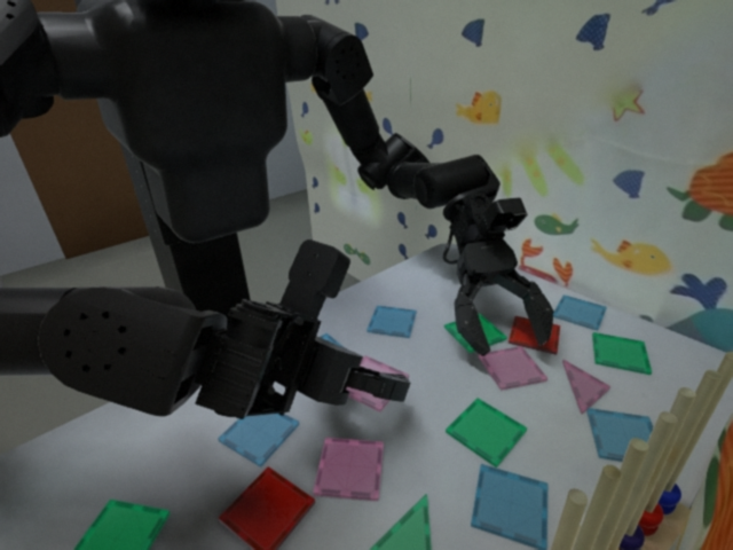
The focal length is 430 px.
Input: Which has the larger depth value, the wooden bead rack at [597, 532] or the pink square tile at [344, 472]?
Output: pink square tile
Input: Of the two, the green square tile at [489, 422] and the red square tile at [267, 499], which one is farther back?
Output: green square tile
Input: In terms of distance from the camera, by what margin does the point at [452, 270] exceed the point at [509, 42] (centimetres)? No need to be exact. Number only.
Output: 18
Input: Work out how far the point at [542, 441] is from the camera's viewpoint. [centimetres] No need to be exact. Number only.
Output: 54
